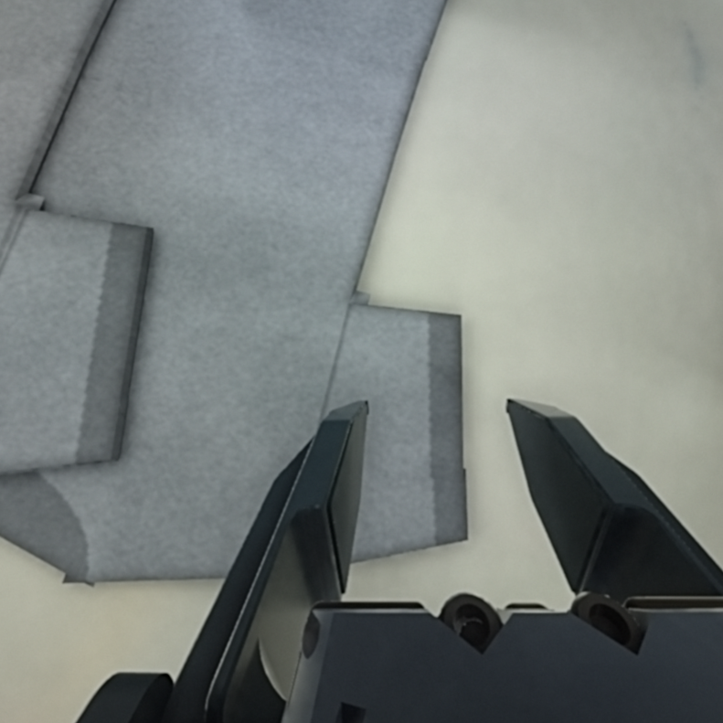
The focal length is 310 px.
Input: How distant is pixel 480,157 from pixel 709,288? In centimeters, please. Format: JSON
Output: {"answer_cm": 13}
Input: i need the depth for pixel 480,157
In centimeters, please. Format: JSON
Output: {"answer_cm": 15}
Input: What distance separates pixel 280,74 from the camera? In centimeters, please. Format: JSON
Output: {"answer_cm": 16}
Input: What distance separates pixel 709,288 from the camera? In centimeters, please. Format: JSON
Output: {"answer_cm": 13}
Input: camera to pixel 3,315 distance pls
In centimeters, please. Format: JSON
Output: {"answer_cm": 15}
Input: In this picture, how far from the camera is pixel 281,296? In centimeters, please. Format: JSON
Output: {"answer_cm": 14}
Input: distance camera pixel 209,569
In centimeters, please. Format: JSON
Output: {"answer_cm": 13}
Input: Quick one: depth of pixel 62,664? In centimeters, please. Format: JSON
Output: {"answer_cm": 14}
